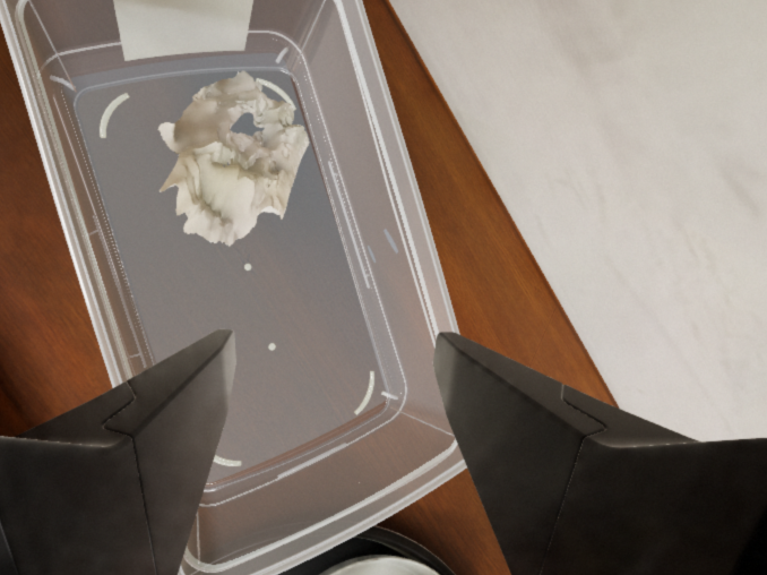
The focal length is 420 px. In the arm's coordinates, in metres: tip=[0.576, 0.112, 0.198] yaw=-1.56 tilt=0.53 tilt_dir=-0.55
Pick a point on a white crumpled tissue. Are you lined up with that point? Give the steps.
White crumpled tissue: at (205, 139)
Spot straight below the gripper: (231, 327)
Offset right in the picture ≈ -0.024 m
Offset up in the picture ≈ 0.122 m
Picture right, in the arm's axes = (cos(yaw), sin(yaw)) = (cos(-1.56), sin(-1.56)) = (0.011, -1.000)
Picture up, in the arm's axes = (-sin(yaw), cos(yaw)) = (1.000, 0.011)
Move = offset right * picture right + offset up * picture up = -0.024 * (0.011, -1.000) + 0.122 * (1.000, 0.011) = (0.122, 0.025) m
Goal = tip + move = (0.576, 0.112) + (0.122, 0.025) = (0.698, 0.137) m
Length of the move = sqrt(0.122^2 + 0.025^2) = 0.125 m
Lined up (within 0.02 m)? 0.125 >= 0.02, so no
